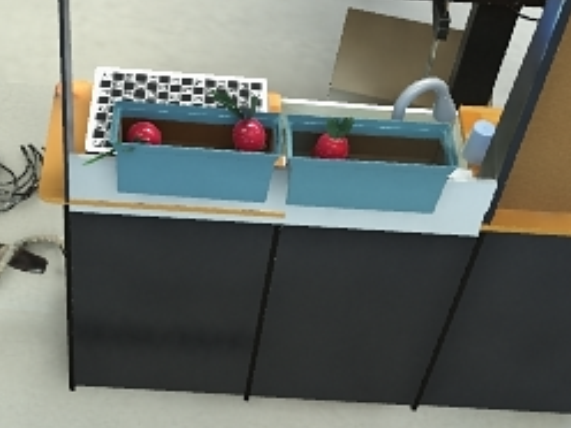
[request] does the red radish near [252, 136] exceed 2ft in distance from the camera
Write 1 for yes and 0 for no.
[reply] 1
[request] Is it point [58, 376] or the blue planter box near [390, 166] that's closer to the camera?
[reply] Closer: the blue planter box near [390, 166]
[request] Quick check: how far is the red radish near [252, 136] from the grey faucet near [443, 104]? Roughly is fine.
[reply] 1ft or so.
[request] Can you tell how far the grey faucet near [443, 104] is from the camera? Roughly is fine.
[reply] Around 6ft.
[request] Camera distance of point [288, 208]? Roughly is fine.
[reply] The depth is 6ft.
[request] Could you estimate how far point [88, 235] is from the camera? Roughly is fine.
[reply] 6ft, roughly.
